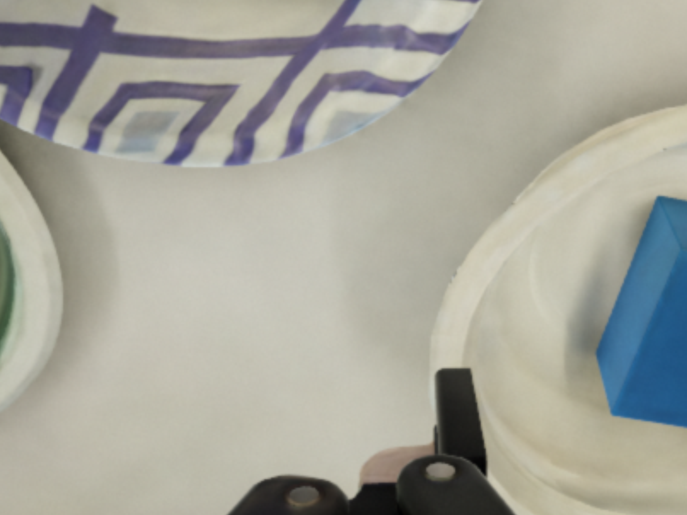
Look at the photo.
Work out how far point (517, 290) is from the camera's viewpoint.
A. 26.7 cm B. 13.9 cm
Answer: A
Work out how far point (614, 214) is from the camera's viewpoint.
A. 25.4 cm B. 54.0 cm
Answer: A
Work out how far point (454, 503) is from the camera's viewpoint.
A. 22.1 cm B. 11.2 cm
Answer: B
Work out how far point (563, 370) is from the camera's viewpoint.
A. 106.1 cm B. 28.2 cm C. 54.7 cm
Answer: B
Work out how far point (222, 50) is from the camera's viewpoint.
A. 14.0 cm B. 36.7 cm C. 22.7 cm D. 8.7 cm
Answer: C
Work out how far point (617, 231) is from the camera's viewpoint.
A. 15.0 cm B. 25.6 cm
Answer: B
